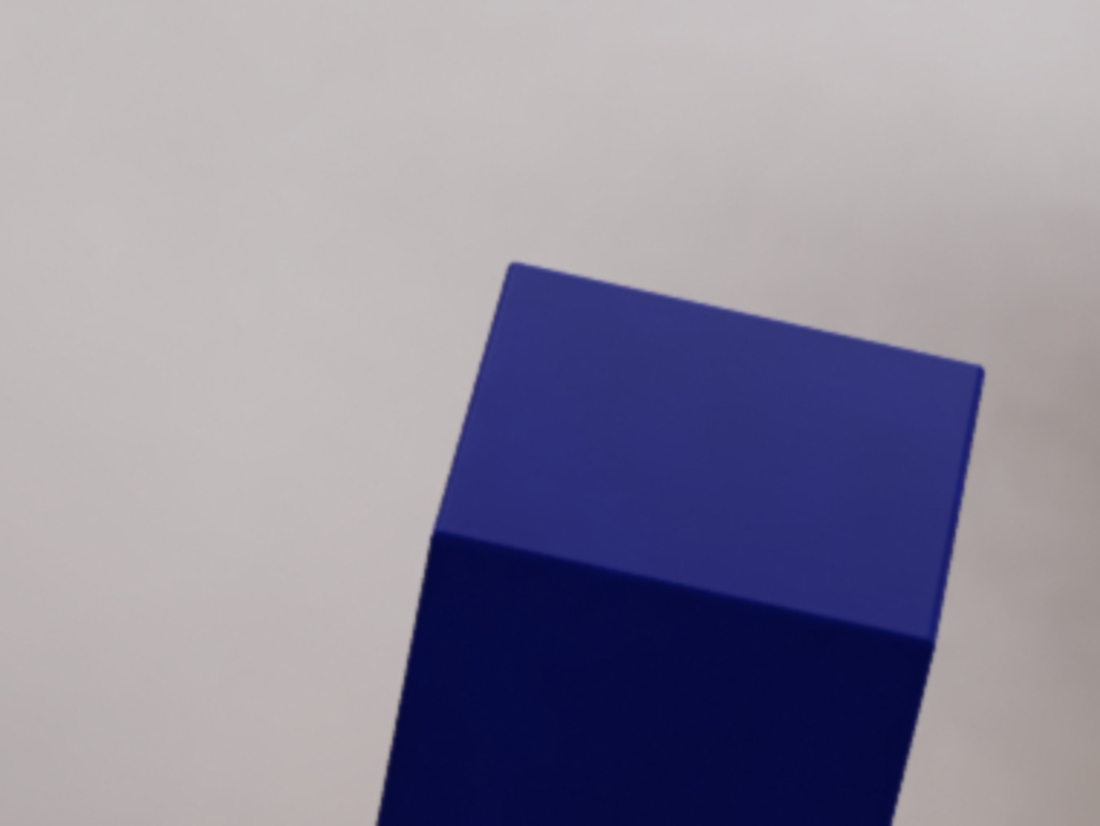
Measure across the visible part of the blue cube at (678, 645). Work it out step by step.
True span ≈ 6.0 cm
Endpoints: (421, 589), (923, 700)
Apparent span = sqrt((923 - 421)^2 + (700 - 589)^2) = 514 px
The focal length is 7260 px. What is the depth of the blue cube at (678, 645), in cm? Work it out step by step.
Depth = focal length * true span / apparent span = 7260 * 6.0 / 514 = 84.7 cm
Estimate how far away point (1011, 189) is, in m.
1.145
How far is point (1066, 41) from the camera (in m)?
1.183
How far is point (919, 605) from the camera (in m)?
0.848
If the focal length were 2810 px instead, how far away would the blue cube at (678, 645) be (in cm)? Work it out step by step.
Depth = focal length * true span / apparent span = 2810 * 6.0 / 514 = 32.8 cm
